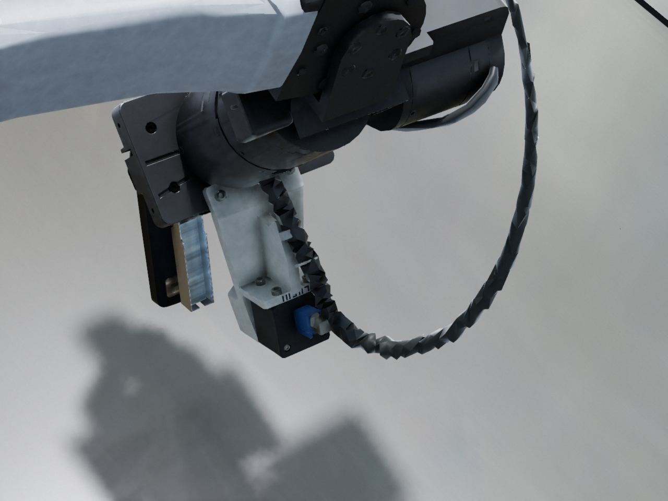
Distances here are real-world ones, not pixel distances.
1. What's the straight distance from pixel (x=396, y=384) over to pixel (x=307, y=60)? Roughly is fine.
They're about 40 centimetres apart.
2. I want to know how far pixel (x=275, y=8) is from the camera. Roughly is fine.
Depth: 63 centimetres.
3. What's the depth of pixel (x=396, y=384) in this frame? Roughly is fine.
Approximately 103 centimetres.
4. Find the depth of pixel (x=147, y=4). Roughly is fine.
Roughly 60 centimetres.
